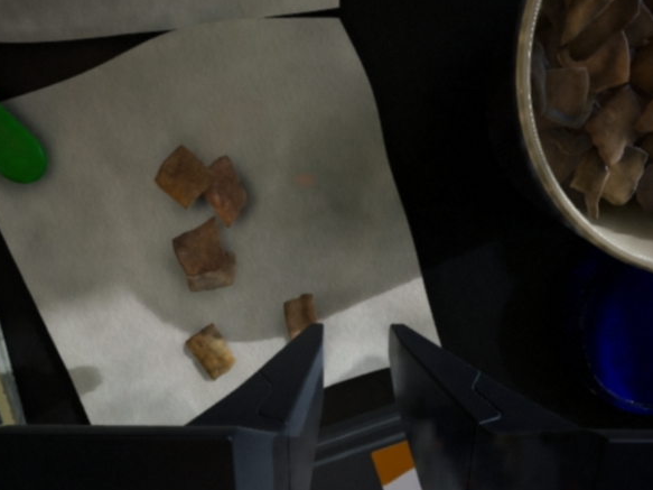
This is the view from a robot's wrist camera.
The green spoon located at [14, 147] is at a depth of 14.1 centimeters.
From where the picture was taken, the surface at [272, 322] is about 16.2 centimeters away.
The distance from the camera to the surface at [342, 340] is 16.4 centimeters.
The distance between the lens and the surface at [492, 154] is 15.6 centimeters.
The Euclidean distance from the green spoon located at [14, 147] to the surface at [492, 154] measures 19.4 centimeters.
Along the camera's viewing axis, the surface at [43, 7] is 14.0 centimeters out.
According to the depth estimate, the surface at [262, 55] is 14.4 centimeters from the camera.
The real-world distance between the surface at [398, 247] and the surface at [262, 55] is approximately 9.7 centimeters.
